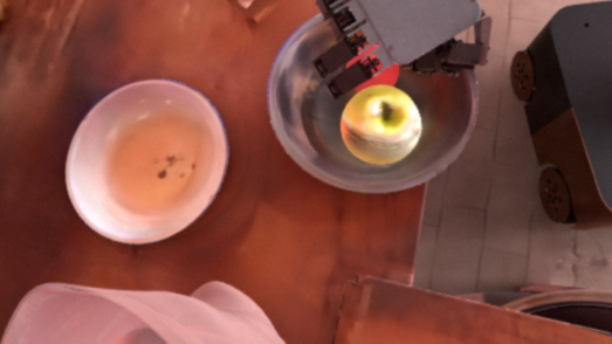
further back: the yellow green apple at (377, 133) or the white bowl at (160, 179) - The white bowl.
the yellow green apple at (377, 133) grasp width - 8.4 centimetres.
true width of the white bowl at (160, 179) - 20.3 centimetres.
